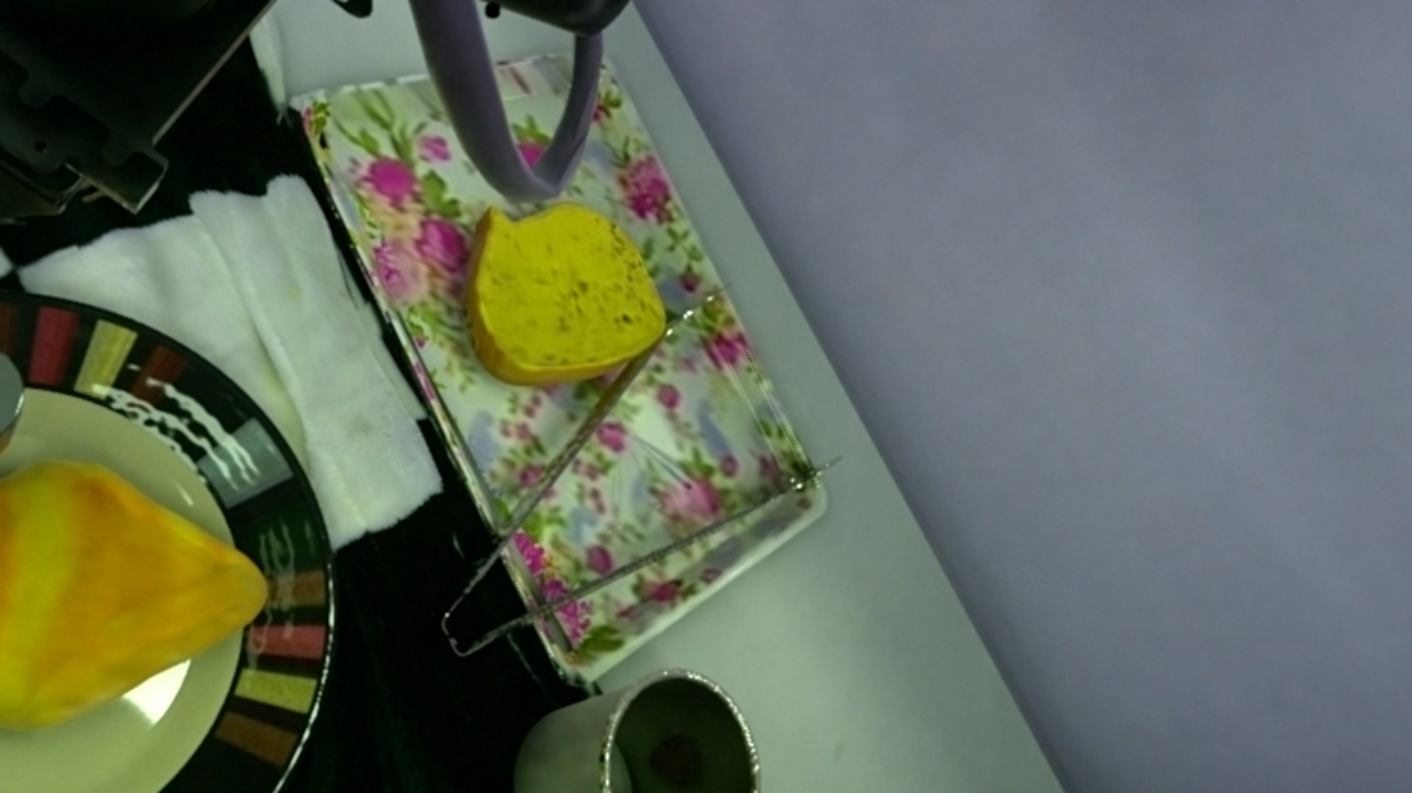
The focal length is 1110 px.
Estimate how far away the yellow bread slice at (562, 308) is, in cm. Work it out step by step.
True size ≈ 9.4 cm
Edge pixels: (558, 203), (566, 383)
Apparent size = √((566 − 558)² + (383 − 203)²) = 180 px
Depth = focal length × true size / apparent size = 1110 × 9.4 / 180 = 58.0 cm
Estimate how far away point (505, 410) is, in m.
0.544
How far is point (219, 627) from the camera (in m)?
0.392
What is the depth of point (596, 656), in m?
0.516
